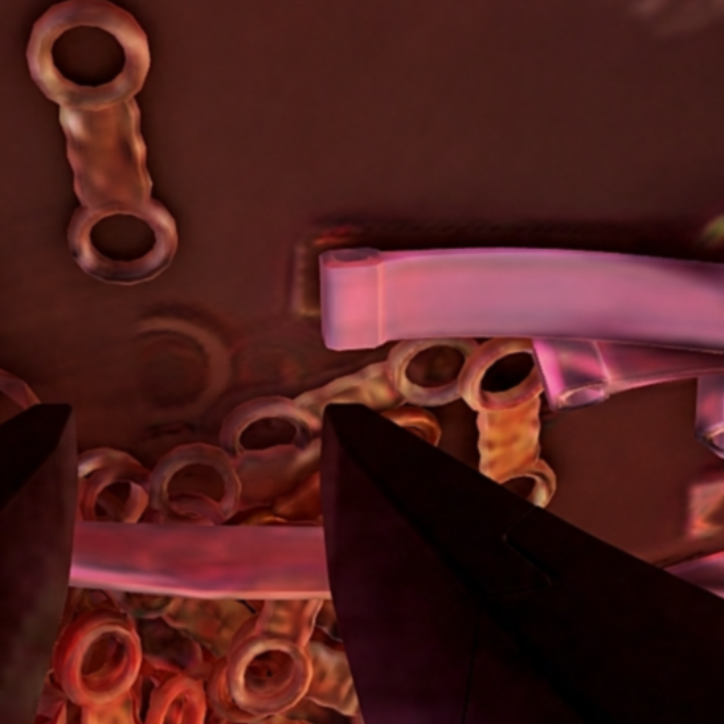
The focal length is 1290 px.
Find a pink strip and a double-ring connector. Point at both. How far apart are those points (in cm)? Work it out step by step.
Pink strip: at (687, 302), depth ≈ 24.5 cm
Double-ring connector: at (114, 121), depth ≈ 22.5 cm
Difference in the image plane ≈ 11.2 cm
Depth difference = 24.5 − 22.5 = 2.0 cm
Total distance = √(difference in the image plane² + depth difference²) = √(11.2² + 2.0²) = 11.4 cm
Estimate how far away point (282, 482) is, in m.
0.279
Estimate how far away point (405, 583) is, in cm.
9.8
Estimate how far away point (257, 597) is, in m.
0.260
